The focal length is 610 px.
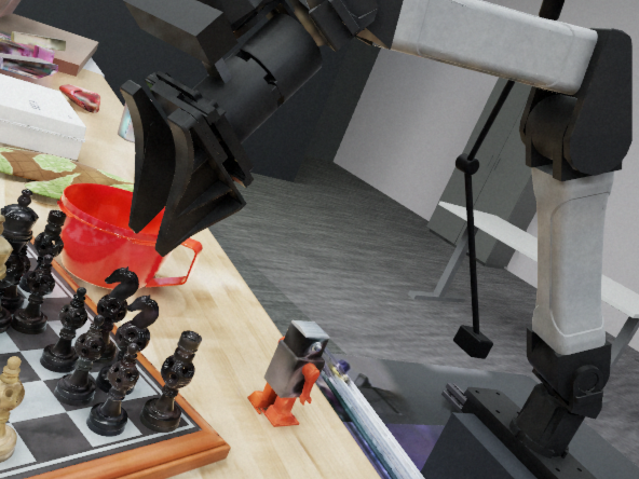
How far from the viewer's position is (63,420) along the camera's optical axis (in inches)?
16.96

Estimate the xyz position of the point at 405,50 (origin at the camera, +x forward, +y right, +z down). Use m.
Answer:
(0.499, 0.070, -0.155)

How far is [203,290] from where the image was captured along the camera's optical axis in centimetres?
77.9

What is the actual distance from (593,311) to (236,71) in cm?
43.7

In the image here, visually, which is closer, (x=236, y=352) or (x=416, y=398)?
(x=236, y=352)

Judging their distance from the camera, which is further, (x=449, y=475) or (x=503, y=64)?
(x=449, y=475)

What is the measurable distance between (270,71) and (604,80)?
0.288 meters

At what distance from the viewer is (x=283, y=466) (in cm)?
51.3

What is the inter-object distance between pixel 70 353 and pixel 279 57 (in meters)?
0.288

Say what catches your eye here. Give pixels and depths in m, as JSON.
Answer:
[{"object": "black rook", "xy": [179, 377], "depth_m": 0.449}]

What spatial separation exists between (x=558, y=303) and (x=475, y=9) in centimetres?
30.9

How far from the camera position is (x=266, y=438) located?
54.0cm

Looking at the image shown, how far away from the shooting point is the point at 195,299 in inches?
29.39

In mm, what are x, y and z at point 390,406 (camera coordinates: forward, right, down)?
(983, 114, 270)

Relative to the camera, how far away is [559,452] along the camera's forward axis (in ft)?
2.283

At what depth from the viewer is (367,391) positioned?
1.000m

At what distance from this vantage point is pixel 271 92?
48.2cm

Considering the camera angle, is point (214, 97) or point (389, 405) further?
point (389, 405)
